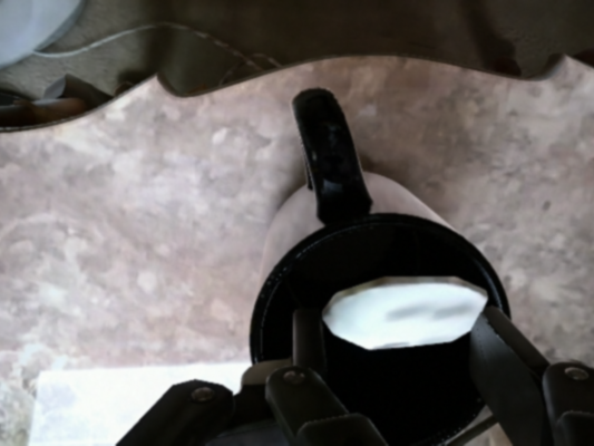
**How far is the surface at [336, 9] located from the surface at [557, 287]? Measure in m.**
0.59

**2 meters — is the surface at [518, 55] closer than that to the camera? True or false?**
True

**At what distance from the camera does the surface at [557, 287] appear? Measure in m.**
0.28

